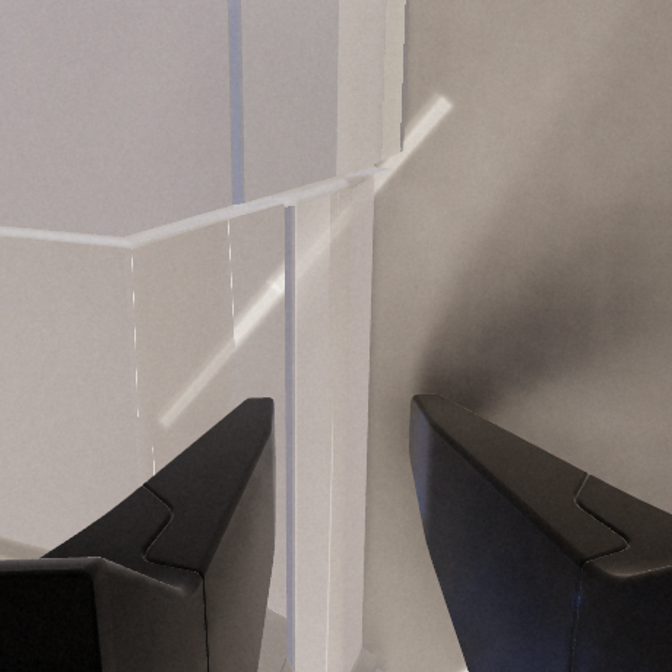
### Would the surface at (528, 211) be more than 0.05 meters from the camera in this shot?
Yes.

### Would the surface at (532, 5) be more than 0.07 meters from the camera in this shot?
Yes.

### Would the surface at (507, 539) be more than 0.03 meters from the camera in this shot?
Yes.

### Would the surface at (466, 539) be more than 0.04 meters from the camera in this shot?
Yes.

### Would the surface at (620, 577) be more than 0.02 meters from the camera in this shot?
Yes.

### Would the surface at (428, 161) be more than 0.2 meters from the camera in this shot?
No.

